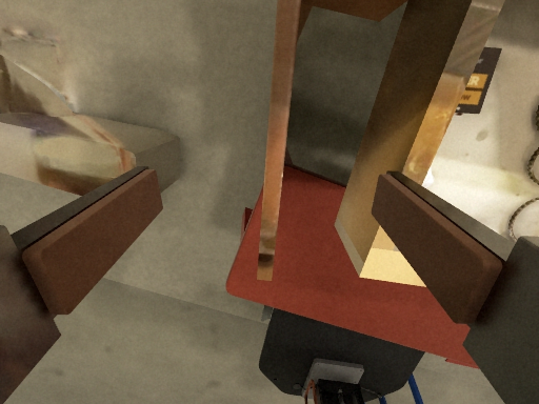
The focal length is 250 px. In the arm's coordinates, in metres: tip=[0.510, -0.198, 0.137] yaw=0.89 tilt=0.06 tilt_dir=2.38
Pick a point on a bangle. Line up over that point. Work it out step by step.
Bangle: at (514, 216)
Spot straight below the gripper: (269, 142)
Offset right in the picture: about 0.285 m
Offset up in the picture: about -0.092 m
Picture right, in the arm's axes = (cos(yaw), sin(yaw)) = (cos(0.89), sin(0.89)) = (0.629, 0.777)
Picture up, in the arm's axes = (-sin(yaw), cos(yaw)) = (-0.777, 0.629)
Move = offset right * picture right + offset up * picture up = 0.285 * (0.629, 0.777) + (-0.092) * (-0.777, 0.629) = (0.251, 0.164) m
New position = tip + move = (0.510, -0.198) + (0.251, 0.164) = (0.761, -0.034) m
Length of the move = sqrt(0.251^2 + 0.164^2) = 0.300 m
Lined up to begin with (within 0.02 m)? 0.300 >= 0.02, so no
